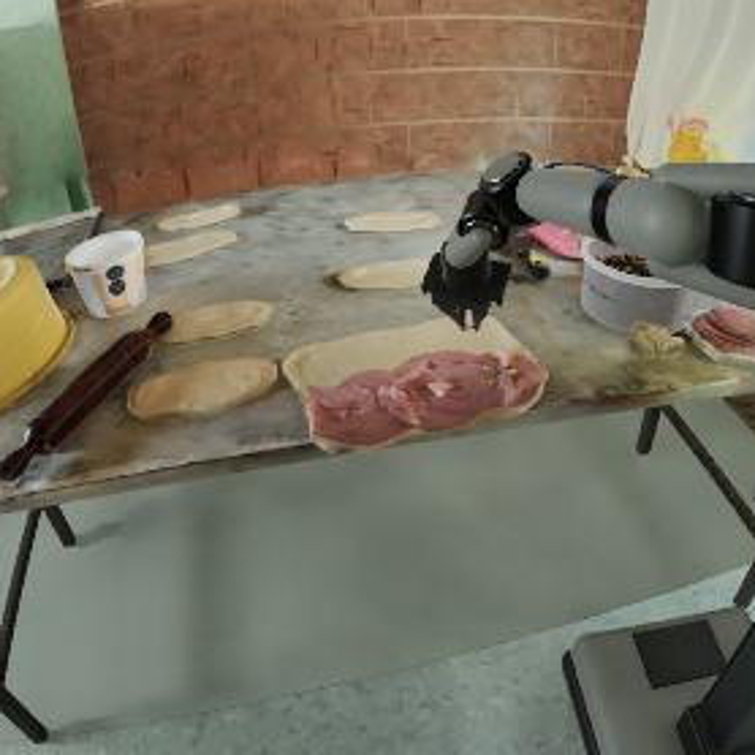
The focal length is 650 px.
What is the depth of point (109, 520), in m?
1.95
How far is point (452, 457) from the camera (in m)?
2.16
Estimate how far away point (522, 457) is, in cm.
215.6
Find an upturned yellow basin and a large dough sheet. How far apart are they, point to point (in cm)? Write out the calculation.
Upturned yellow basin: at (4, 354), depth ≈ 82.6 cm
Large dough sheet: at (490, 340), depth ≈ 92.7 cm
Offset across the image ≈ 72.5 cm
Depth offset = 92.7 − 82.6 = 10.1 cm
Total distance = √(offset across the image² + depth offset²) = √(72.5² + 10.1²) = 73.2 cm
